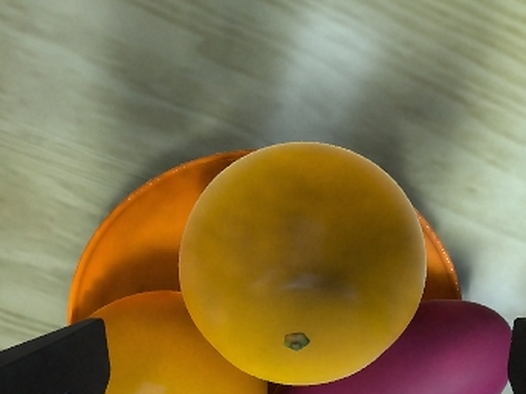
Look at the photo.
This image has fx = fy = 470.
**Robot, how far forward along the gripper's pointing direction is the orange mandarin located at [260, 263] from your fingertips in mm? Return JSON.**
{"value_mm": 20}

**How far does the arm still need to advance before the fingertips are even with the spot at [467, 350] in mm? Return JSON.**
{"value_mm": 42}

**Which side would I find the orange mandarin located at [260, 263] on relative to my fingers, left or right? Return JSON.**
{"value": "left"}

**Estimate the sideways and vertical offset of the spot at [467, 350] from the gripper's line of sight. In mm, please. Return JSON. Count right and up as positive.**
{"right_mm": 50, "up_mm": -33}

